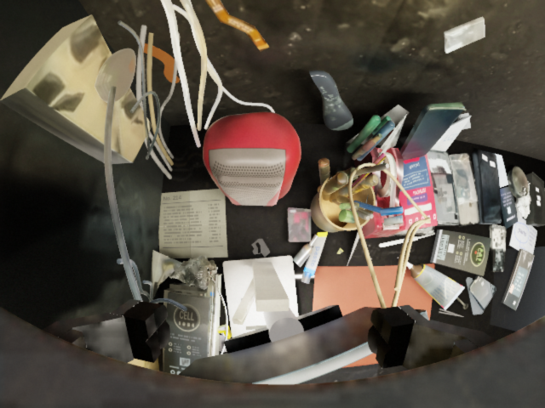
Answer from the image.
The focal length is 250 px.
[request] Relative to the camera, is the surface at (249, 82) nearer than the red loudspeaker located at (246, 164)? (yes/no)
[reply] no
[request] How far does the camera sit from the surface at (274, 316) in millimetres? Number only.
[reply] 247
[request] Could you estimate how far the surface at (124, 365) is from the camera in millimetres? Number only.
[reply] 33
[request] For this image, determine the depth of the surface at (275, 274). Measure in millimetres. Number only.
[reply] 343
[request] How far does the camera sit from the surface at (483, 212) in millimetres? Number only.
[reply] 433
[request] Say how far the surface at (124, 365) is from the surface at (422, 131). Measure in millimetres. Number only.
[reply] 403
